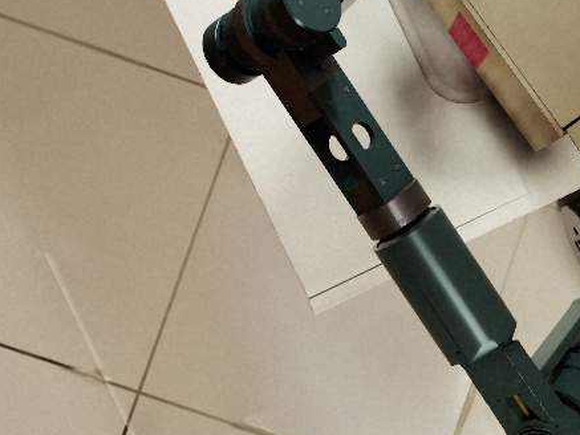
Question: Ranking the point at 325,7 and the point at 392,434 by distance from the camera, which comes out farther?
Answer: The point at 392,434 is more distant.

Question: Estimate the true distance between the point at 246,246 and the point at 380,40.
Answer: My estimate is 2.5 feet.

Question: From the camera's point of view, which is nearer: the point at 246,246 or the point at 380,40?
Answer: The point at 380,40, by the look of it.

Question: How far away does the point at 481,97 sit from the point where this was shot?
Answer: Depth: 4.2 feet.

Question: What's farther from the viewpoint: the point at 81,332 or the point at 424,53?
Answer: The point at 81,332 is more distant.

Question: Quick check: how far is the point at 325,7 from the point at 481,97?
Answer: approx 1.5 feet

